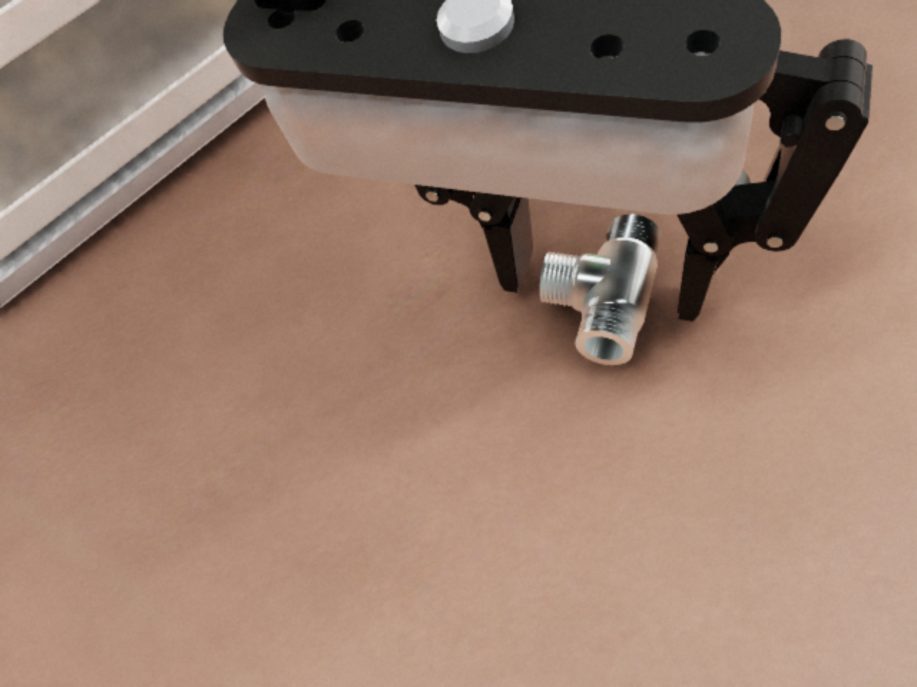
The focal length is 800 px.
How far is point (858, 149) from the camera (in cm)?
33.7
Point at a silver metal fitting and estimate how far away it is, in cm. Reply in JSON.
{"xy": [599, 278], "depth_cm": 28.9}
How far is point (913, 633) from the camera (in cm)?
22.9
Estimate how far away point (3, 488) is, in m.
0.298
